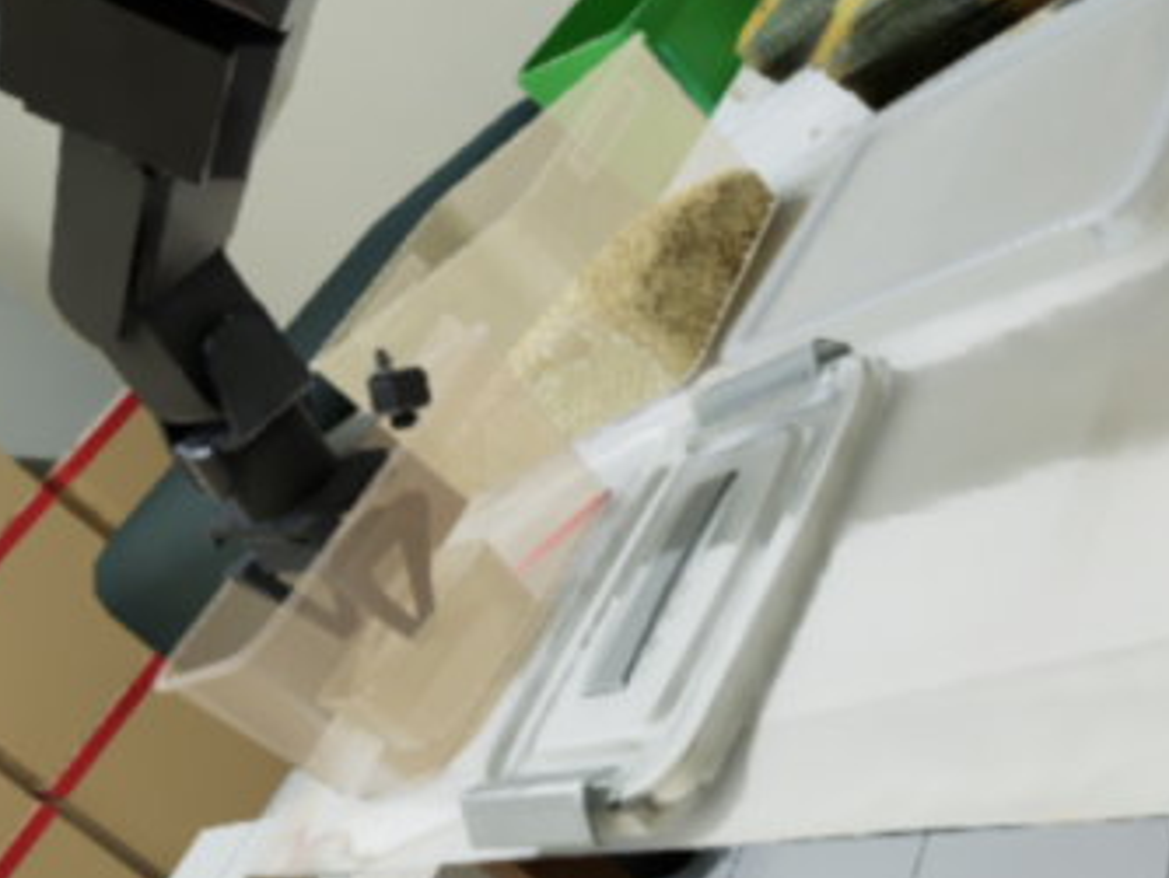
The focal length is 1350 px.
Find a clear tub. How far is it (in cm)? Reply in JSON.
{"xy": [397, 687], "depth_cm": 64.4}
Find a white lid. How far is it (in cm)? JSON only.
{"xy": [743, 477], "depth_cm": 61.2}
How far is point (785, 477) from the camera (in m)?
0.595
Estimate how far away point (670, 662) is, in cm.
54.0
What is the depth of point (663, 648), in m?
0.553
